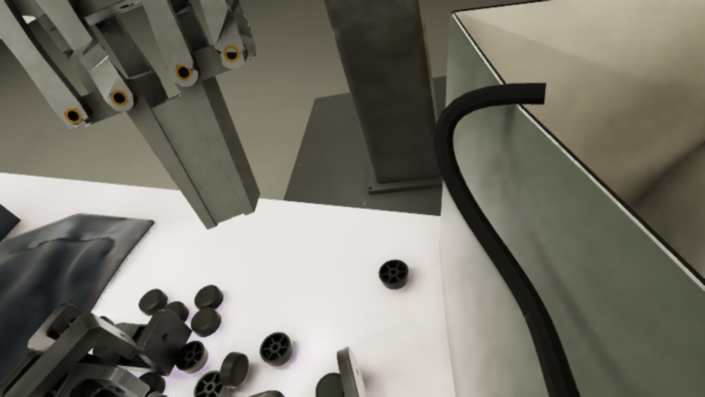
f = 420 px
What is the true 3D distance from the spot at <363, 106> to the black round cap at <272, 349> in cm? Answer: 53.0
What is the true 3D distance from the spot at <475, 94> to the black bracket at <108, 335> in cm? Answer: 30.9
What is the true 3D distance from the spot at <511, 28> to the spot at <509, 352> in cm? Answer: 10.3
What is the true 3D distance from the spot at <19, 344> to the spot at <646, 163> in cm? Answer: 48.3
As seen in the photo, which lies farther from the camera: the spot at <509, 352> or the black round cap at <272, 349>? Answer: black round cap at <272, 349>
